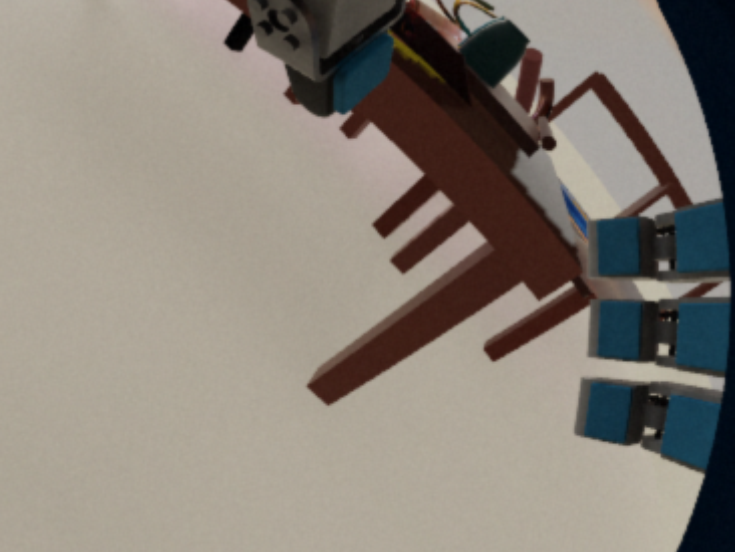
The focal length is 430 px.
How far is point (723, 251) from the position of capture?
0.343 ft

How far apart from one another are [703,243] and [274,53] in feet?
0.467

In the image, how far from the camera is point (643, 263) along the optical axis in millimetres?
143

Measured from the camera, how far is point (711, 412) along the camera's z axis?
10.2cm

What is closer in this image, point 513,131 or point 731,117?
point 731,117

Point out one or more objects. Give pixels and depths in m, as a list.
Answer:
- brown wooden tray [436, 45]: 0.465 m
- dark teal cup [484, 51]: 0.513 m

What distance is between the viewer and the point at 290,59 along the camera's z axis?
0.089 metres

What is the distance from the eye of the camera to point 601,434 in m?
0.143

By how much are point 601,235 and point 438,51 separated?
1.327 ft

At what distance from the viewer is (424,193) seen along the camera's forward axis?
3.315ft

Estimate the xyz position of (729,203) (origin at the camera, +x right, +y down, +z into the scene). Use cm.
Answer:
(1.4, -0.3, 1.3)

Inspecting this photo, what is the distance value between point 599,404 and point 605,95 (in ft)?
6.248

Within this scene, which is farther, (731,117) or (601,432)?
(601,432)

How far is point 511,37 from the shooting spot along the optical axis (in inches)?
19.55

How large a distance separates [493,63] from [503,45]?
30mm

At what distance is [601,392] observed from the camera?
5.78 inches

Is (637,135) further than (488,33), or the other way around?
(637,135)

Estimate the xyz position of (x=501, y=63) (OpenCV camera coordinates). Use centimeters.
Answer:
(18.1, -29.3, 51.8)
